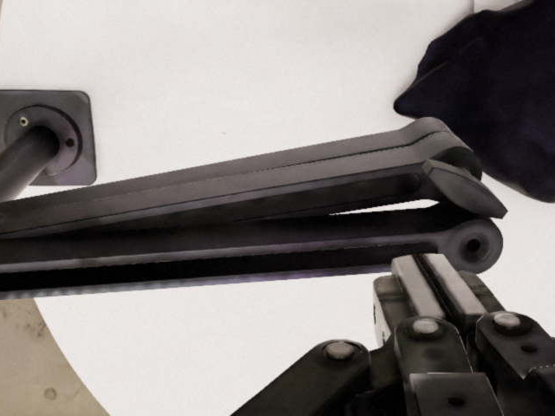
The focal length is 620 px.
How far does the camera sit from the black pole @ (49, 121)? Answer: 463mm
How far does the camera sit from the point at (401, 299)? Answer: 146mm
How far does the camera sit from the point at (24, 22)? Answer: 445mm
